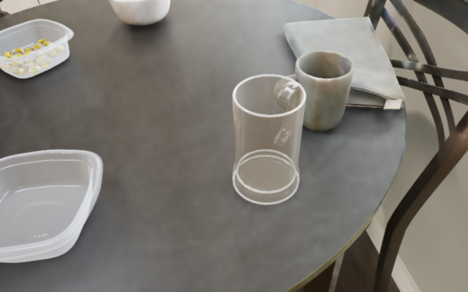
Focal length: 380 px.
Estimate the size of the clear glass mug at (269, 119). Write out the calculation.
Physical span ≈ 17.4 cm
Edge pixels: (269, 74), (269, 204)
Span in the image = 204 - 74 = 130 px
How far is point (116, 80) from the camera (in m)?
0.775
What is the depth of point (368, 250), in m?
1.297
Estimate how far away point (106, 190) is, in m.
0.558
